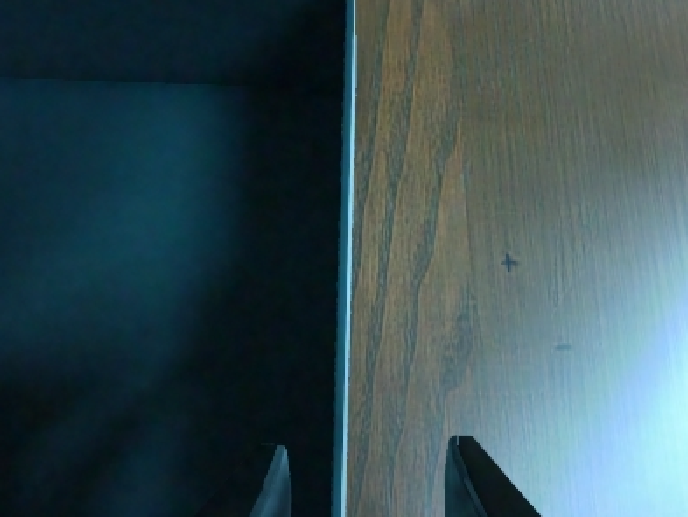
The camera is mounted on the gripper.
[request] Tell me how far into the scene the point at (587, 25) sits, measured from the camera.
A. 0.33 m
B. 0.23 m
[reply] B
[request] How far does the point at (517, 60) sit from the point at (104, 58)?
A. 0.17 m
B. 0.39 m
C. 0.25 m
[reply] A
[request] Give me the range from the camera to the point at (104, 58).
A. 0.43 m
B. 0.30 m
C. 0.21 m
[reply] C
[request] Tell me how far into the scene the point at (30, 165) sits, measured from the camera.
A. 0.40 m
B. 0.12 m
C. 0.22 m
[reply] C
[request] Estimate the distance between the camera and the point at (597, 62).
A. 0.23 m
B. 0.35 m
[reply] A
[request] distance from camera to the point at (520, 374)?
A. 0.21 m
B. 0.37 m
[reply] A
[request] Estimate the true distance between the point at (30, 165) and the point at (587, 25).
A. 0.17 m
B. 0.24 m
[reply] B
